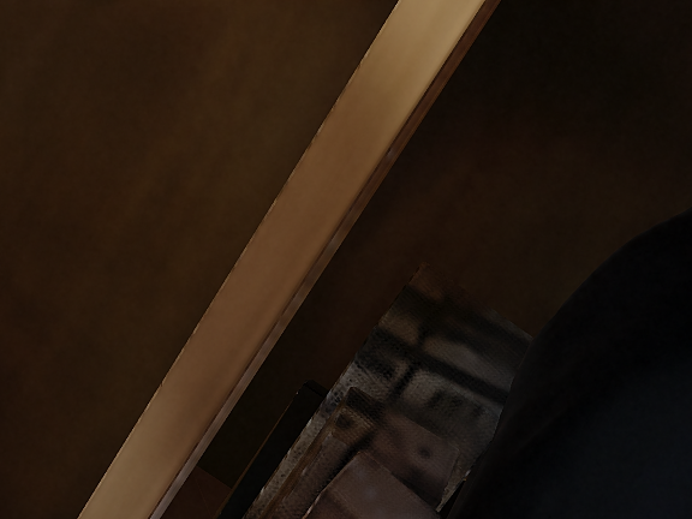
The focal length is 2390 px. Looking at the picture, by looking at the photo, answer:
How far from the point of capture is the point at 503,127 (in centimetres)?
128.8

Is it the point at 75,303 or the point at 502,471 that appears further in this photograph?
the point at 75,303

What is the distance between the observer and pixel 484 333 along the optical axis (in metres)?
1.151

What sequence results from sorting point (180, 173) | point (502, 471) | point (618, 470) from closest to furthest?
point (618, 470) < point (502, 471) < point (180, 173)

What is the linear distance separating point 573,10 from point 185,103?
241 mm

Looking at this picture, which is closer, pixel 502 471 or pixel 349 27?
pixel 502 471

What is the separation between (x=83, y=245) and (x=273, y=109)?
17.0 cm

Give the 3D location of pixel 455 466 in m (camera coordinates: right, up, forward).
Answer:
(0.052, -0.099, 1.136)

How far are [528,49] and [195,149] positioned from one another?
217 mm

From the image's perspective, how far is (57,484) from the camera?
1.541 metres

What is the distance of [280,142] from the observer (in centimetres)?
134.3

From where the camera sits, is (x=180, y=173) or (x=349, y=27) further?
(x=180, y=173)

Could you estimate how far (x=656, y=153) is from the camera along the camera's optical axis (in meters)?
1.264

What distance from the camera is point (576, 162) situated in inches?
50.53

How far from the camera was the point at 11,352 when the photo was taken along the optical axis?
149.6 centimetres

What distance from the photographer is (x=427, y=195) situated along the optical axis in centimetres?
132.7

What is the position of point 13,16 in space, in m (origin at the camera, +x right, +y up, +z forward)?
(-0.190, 0.139, 1.361)

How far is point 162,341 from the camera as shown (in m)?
1.448

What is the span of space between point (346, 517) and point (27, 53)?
43.2 centimetres

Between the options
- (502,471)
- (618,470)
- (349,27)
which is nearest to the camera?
(618,470)

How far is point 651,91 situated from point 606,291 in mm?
208

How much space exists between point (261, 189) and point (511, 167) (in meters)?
0.153

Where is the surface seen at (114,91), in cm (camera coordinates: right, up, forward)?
(-13.2, 9.6, 136.4)
